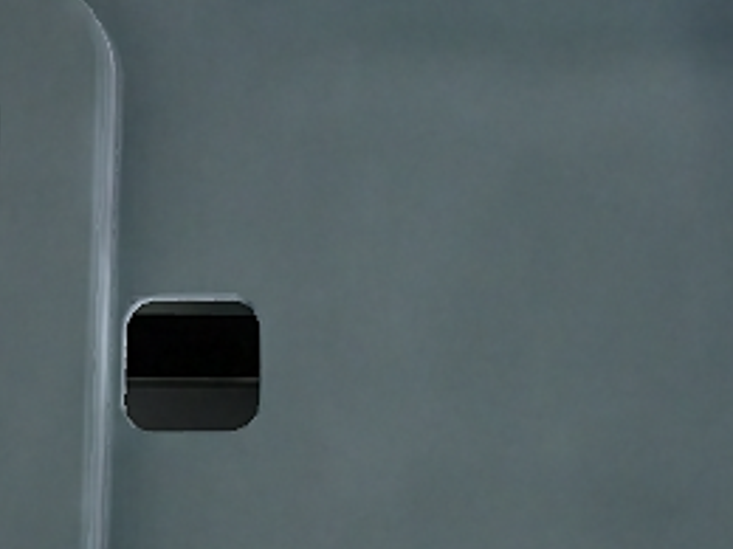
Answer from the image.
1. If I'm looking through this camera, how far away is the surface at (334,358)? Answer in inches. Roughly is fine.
3 inches
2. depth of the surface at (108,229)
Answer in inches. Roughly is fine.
3 inches
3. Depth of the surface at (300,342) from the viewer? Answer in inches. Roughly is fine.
3 inches
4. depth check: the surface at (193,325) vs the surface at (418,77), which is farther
the surface at (193,325)
